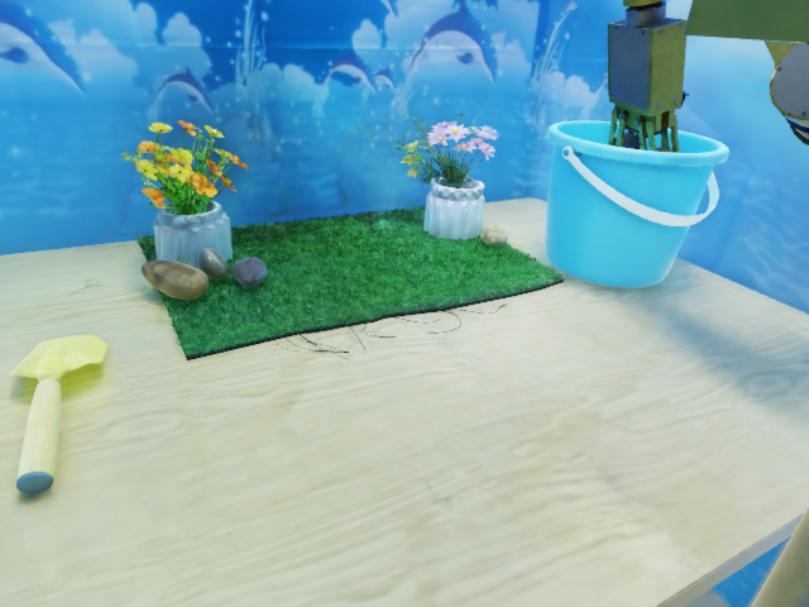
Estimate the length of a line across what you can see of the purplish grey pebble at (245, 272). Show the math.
True size ≈ 3.7 cm
Edges: (235, 278), (263, 264)
Apparent size = √((263 - 235)² + (278 - 264)²) = 31 px
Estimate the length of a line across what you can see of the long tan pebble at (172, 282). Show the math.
True size ≈ 4.0 cm
Edges: (170, 295), (178, 261)
Apparent size = √((178 - 170)² + (295 - 261)²) = 35 px
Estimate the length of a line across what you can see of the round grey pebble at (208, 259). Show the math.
True size ≈ 3.9 cm
Edges: (200, 251), (224, 276)
Apparent size = √((224 - 200)² + (276 - 251)²) = 35 px
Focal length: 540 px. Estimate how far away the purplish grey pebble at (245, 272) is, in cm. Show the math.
Distance = focal length × true size / apparent size = 540 × 3.7 / 31 = 64.5 cm
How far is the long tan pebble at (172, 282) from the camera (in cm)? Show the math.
Distance = focal length × true size / apparent size = 540 × 4.0 / 35 = 61.7 cm
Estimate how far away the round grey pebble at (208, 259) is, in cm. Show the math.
Distance = focal length × true size / apparent size = 540 × 3.9 / 35 = 60.2 cm
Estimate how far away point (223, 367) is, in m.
0.496
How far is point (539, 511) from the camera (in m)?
0.370
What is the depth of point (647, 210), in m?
0.620
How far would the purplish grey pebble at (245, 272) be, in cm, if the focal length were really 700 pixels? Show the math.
Distance = focal length × true size / apparent size = 700 × 3.7 / 31 = 83.5 cm
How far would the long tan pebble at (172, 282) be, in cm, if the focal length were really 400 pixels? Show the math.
Distance = focal length × true size / apparent size = 400 × 4.0 / 35 = 45.7 cm
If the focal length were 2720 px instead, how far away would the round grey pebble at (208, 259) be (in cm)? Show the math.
Distance = focal length × true size / apparent size = 2720 × 3.9 / 35 = 303.1 cm
